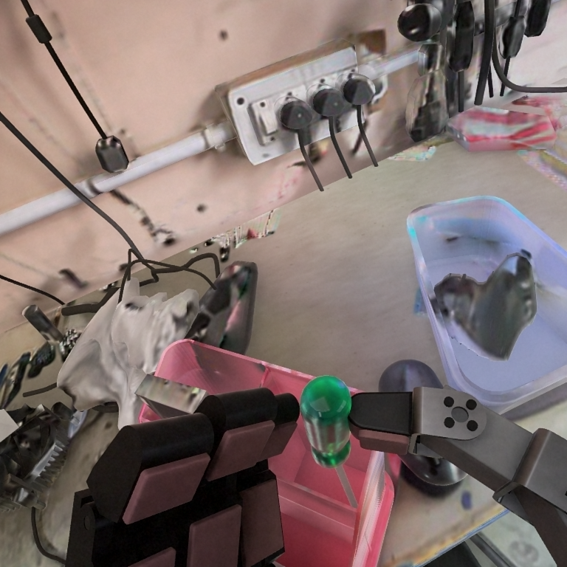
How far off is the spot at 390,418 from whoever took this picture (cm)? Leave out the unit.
17.1

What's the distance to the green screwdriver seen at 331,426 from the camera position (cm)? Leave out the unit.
17.1

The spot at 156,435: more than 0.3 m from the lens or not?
no

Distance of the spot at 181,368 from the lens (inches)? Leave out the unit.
11.6

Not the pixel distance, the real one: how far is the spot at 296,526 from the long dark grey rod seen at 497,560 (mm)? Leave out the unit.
186

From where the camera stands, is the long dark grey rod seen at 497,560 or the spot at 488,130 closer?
long dark grey rod seen at 497,560

